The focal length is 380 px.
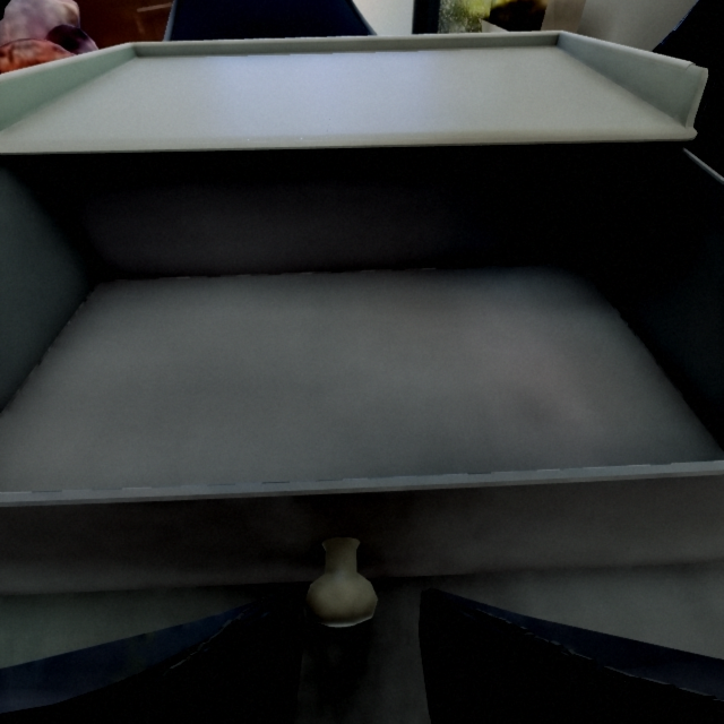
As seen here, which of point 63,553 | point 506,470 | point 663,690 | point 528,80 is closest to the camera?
point 663,690

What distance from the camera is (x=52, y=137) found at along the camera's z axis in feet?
0.45

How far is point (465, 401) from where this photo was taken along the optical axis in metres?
0.13

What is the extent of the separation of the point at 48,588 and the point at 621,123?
8.66 inches

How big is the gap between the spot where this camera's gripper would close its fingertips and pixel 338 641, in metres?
0.03

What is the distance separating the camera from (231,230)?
168 mm

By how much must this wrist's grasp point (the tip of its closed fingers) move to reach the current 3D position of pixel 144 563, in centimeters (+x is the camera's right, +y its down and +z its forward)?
(-4.6, -0.1, 0.5)

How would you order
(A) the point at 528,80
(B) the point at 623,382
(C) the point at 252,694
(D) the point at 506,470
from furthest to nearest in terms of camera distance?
(A) the point at 528,80, (B) the point at 623,382, (D) the point at 506,470, (C) the point at 252,694

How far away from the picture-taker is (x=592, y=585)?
0.322ft

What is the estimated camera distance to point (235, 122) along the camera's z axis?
0.467ft

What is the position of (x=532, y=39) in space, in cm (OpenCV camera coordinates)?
(9.5, -18.1, 21.4)

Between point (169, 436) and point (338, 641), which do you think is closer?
point (338, 641)

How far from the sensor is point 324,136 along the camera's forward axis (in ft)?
0.43

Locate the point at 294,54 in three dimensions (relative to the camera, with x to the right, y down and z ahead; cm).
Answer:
(-3.9, -17.6, 21.9)

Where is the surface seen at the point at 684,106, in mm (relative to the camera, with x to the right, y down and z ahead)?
(108, -86, 128)

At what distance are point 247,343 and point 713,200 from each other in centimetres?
16.3

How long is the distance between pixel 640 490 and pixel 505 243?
5.53 inches

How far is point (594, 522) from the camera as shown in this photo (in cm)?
7.3

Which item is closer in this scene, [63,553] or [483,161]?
[63,553]

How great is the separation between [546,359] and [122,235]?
7.28 inches

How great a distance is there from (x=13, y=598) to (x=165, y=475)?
44mm

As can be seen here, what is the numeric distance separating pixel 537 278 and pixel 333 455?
12.9cm

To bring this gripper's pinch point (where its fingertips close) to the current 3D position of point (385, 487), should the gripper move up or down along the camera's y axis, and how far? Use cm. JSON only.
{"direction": "up", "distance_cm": 2.5}

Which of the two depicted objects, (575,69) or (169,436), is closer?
(169,436)

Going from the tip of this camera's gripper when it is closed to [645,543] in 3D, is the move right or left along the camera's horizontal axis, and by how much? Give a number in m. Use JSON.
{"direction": "right", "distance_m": 0.063}

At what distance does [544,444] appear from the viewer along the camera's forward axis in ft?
0.39

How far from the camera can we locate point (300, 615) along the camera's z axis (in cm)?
7.5
